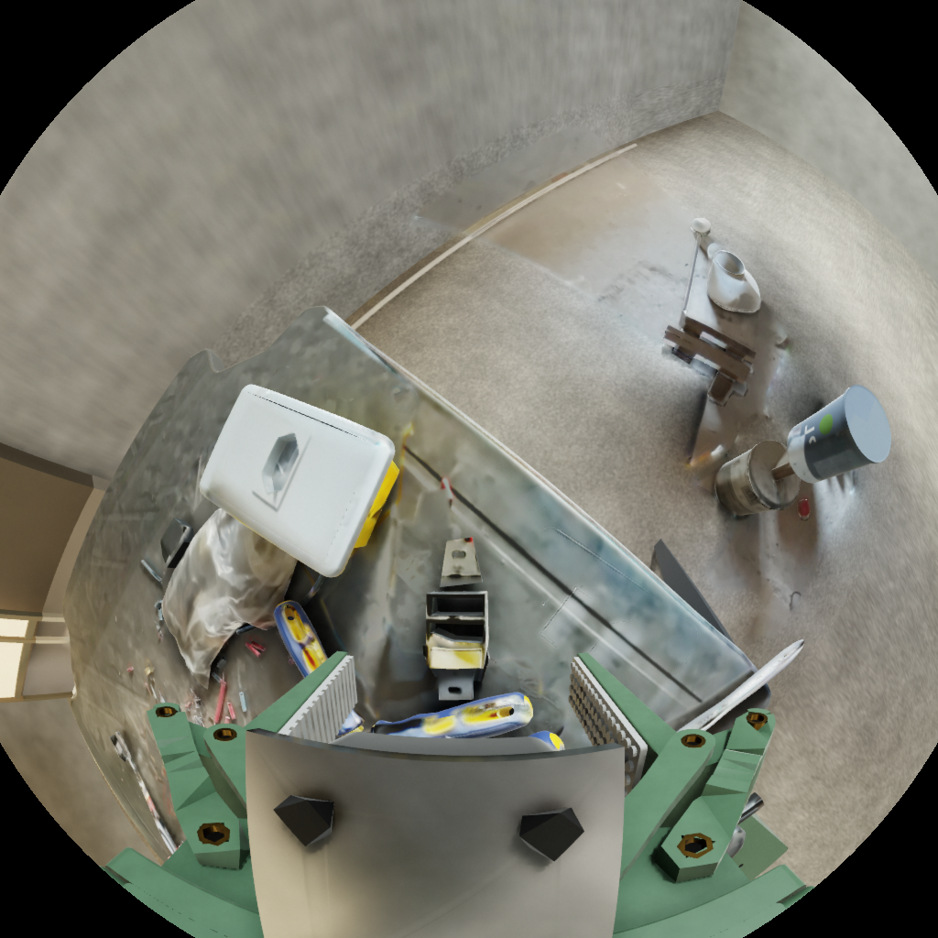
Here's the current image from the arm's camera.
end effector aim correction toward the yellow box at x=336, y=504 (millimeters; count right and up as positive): -62, +73
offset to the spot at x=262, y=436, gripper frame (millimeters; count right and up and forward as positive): -116, +110, +35
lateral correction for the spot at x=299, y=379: left
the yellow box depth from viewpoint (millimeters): 174
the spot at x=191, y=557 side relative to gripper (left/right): left
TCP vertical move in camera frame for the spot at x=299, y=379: up
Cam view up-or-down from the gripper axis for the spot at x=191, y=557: up
